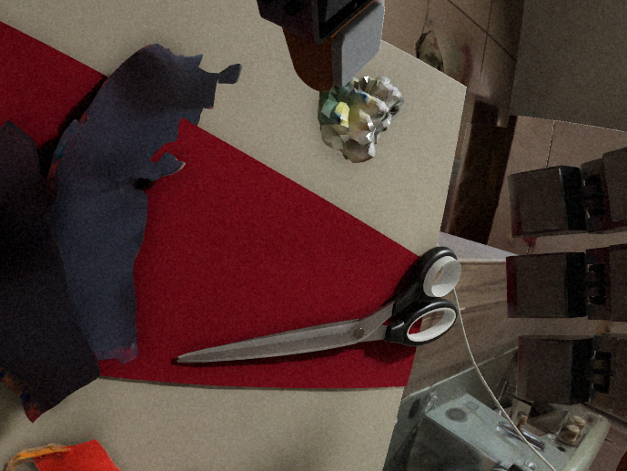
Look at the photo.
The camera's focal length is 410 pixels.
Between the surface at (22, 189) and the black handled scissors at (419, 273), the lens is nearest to the surface at (22, 189).
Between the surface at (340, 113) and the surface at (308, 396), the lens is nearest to the surface at (340, 113).
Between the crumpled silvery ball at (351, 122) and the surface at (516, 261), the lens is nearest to the surface at (516, 261).
